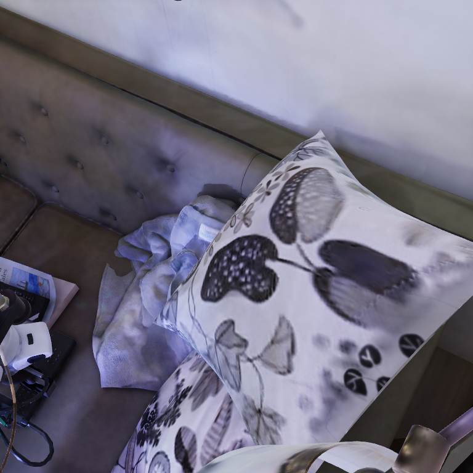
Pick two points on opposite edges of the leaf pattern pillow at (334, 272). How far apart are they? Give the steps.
True size ~ 36.7 cm
Opposite edges: (227, 390), (394, 207)
Apparent size = sqrt((394 - 227)**2 + (390 - 207)**2) = 248 px
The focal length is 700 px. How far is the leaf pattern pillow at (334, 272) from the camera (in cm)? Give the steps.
Distance = focal length * true size / apparent size = 700 * 36.7 / 248 = 103.6 cm
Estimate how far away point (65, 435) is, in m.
1.358
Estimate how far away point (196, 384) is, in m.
1.232
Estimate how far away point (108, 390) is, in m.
1.385
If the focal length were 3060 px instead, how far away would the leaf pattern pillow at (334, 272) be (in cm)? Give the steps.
Distance = focal length * true size / apparent size = 3060 * 36.7 / 248 = 452.8 cm
